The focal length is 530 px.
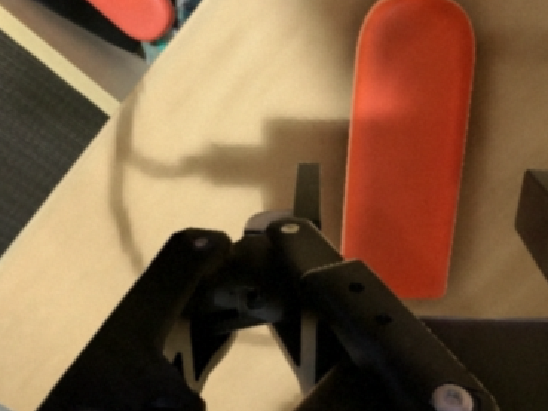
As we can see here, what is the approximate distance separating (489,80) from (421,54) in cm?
3.9

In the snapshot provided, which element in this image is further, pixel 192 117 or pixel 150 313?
pixel 192 117

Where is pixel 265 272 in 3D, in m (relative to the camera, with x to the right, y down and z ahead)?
(-0.001, 0.014, 0.117)

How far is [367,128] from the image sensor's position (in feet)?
0.59

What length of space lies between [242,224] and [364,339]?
147 millimetres

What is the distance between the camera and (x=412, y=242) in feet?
0.66

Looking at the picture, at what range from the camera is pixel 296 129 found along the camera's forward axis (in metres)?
0.20

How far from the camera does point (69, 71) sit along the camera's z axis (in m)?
0.34

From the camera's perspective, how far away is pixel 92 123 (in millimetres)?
1037

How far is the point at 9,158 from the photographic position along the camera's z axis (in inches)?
42.76

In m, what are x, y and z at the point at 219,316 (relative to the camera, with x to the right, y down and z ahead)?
(-0.011, 0.024, 0.122)

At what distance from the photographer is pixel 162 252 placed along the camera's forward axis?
0.372ft

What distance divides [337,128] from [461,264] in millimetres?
83

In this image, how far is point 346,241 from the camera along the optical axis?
8.07 inches

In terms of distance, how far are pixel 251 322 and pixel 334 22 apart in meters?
0.11
